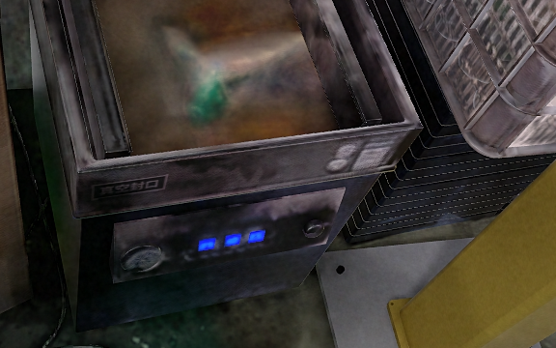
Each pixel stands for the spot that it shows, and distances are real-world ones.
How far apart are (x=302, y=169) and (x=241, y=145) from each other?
0.388 ft

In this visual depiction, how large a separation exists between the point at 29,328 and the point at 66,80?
65.0cm

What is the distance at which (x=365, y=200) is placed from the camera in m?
1.478

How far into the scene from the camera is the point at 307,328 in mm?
1464

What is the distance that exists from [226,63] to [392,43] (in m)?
0.394

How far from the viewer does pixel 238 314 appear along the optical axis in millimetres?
1445

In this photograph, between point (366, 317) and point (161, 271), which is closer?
point (161, 271)

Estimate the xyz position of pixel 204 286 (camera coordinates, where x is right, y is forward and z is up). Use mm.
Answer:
(-129, 1271, -196)

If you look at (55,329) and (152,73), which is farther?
(55,329)

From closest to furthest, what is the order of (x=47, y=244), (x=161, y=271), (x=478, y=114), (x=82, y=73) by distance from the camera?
(x=82, y=73) → (x=478, y=114) → (x=161, y=271) → (x=47, y=244)

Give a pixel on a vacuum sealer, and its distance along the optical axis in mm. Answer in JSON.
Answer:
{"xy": [281, 200], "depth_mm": 1041}

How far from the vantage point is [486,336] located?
3.906ft

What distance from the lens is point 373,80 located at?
102.6cm

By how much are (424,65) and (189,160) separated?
1.710 feet

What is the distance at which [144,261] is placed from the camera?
1.022 m

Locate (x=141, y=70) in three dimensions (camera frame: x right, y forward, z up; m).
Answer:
(-0.182, 0.982, 0.139)

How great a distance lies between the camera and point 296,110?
39.92 inches

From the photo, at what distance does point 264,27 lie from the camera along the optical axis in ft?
3.536
